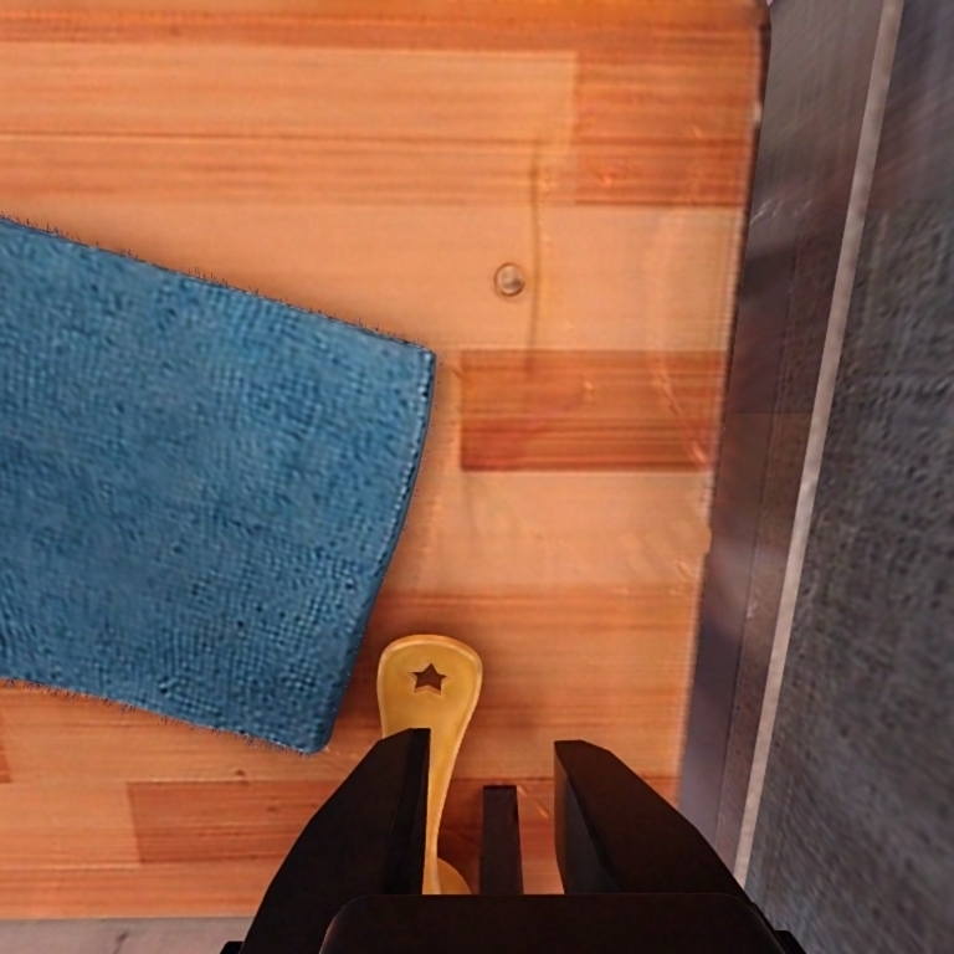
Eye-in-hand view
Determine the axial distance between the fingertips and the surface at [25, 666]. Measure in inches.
0.5
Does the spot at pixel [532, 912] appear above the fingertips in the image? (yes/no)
no
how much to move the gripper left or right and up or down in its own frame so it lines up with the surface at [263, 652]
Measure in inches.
2.2 to the left / 1.0 up
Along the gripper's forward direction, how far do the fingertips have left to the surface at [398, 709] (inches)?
0.9
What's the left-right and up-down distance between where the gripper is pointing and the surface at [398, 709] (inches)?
1.0 to the left / 0.2 up
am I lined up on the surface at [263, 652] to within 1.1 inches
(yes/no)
no
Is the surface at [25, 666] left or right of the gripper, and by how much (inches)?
4.6 to the left
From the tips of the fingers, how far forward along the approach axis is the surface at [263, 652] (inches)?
0.4
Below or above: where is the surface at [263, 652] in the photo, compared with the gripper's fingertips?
above
